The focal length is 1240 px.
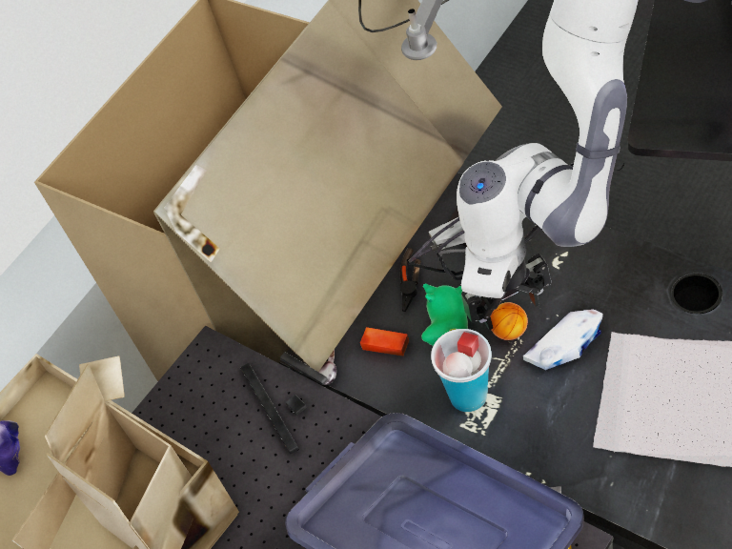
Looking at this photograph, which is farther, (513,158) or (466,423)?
(466,423)

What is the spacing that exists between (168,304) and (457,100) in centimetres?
64.3

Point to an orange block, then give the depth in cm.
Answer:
(369, 342), 209.4 cm

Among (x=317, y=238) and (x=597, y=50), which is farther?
(x=317, y=238)

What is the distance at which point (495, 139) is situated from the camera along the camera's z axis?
3.329m

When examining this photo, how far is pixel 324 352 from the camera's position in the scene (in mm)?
2067

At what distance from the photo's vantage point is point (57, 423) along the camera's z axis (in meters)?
1.624

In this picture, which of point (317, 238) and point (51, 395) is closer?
point (51, 395)

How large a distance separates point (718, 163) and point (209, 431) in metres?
1.707

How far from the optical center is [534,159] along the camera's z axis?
180.9 cm

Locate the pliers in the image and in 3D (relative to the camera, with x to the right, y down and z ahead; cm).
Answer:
(411, 290), at (7.8, 2.7, 214.9)

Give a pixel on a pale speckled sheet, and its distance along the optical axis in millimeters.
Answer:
(674, 402), 1924 millimeters

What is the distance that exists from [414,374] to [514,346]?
0.173 m

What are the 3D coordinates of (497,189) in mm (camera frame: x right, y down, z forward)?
(185, -121, 1754)

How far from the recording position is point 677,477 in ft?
6.123

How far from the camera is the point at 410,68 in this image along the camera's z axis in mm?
2207

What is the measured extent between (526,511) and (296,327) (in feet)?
1.677

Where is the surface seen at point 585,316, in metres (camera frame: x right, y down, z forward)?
(0.361, 0.070, 2.037)

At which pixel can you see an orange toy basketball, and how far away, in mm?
(512, 317), 2021 mm

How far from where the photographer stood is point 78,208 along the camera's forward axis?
206.6 cm

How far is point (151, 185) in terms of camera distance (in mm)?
2348
